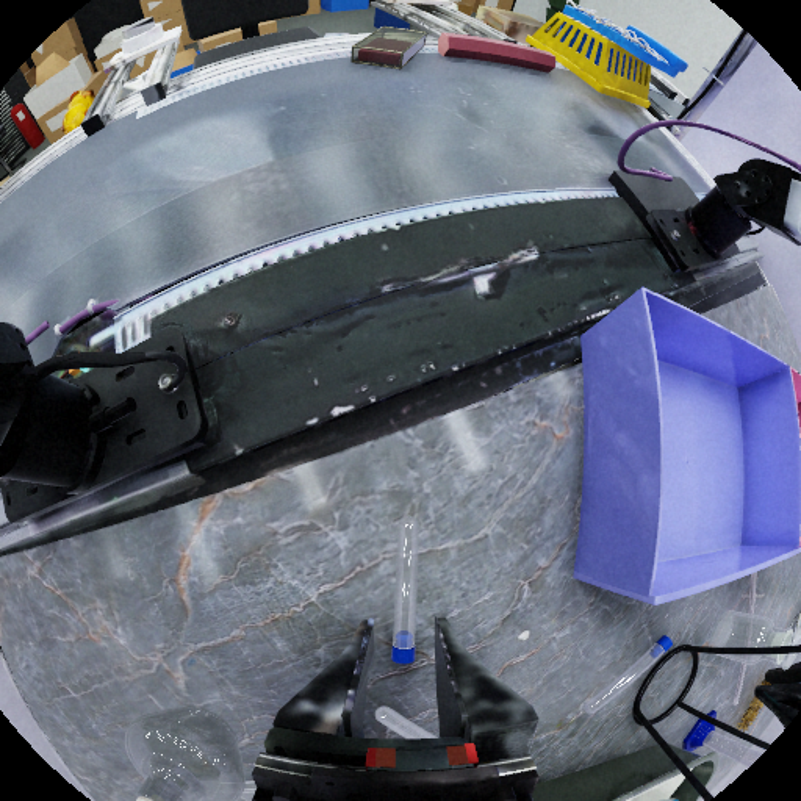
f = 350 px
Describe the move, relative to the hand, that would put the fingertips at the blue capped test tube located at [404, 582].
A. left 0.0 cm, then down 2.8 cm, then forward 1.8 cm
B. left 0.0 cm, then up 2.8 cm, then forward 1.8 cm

B

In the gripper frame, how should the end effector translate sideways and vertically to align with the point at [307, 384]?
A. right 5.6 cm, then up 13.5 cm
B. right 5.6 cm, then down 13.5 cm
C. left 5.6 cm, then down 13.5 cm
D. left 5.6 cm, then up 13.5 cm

D

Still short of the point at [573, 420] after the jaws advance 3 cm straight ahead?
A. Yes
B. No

A

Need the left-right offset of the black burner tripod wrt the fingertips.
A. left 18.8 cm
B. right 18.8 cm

B

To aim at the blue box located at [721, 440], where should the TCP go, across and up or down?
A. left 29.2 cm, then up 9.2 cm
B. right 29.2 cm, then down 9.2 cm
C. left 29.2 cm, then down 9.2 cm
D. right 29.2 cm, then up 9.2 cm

D

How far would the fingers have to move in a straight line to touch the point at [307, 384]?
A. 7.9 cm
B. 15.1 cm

B

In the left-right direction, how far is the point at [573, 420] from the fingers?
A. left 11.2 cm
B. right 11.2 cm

B

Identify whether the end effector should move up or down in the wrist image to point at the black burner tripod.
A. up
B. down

B

